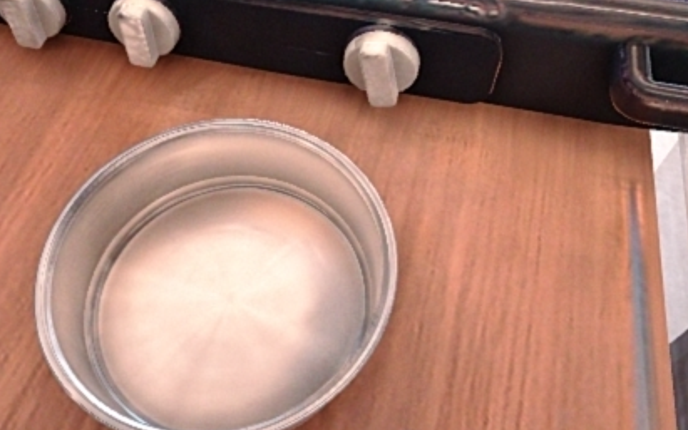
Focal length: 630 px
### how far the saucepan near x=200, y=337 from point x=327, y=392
5.3 centimetres

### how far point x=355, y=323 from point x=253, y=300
3.2 centimetres

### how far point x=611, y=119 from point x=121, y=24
18.2 centimetres

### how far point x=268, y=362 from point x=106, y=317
5.2 centimetres

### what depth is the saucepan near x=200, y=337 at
18.8 centimetres

